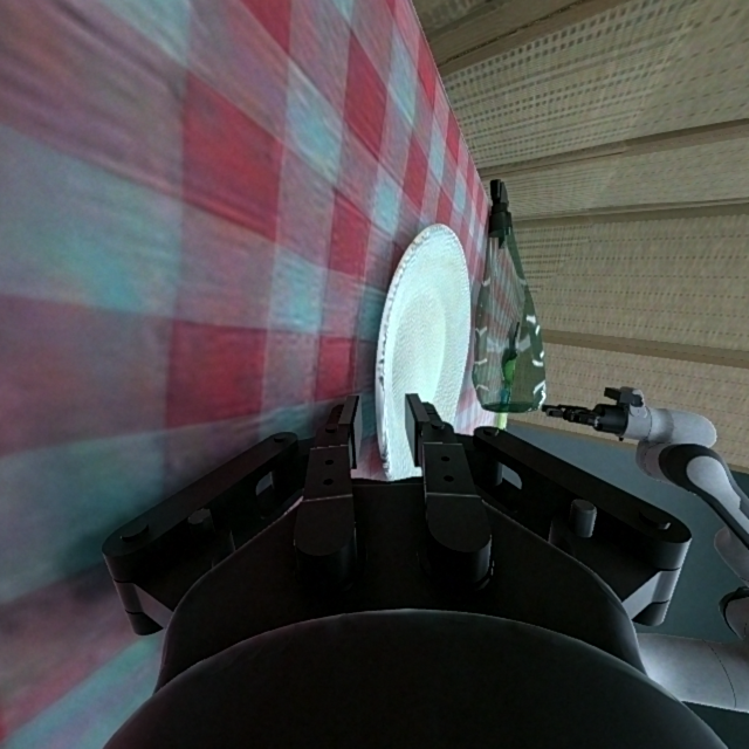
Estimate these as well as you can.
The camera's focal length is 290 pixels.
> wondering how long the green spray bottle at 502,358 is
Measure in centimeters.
24.1
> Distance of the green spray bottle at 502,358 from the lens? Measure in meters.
0.368
